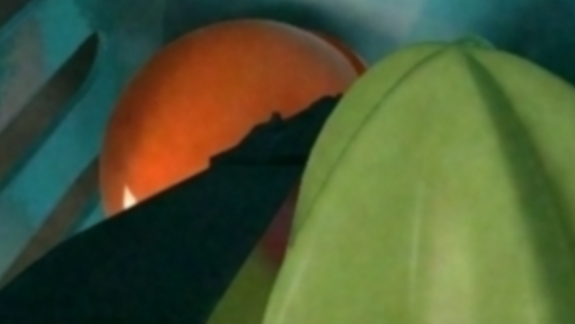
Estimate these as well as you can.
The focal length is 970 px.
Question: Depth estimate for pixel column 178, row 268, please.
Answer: The depth is 3.5 in.

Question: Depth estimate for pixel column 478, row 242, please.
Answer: The depth is 2.6 in.

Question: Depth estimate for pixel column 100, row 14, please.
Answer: The depth is 8.0 in.

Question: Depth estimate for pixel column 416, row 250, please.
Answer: The depth is 2.8 in.

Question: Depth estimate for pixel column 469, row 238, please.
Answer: The depth is 2.6 in.

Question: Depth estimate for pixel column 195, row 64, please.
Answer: The depth is 7.1 in.

